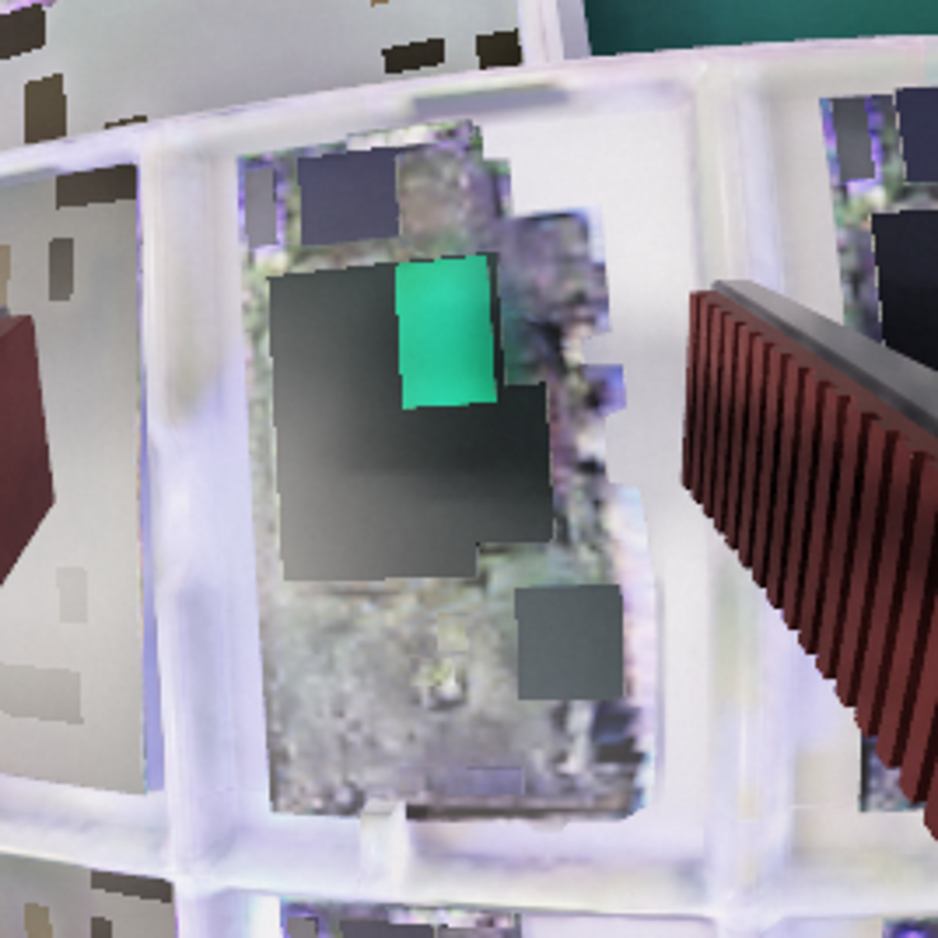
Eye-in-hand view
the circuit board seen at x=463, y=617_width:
4.9 centimetres
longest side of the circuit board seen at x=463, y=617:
9.5 centimetres
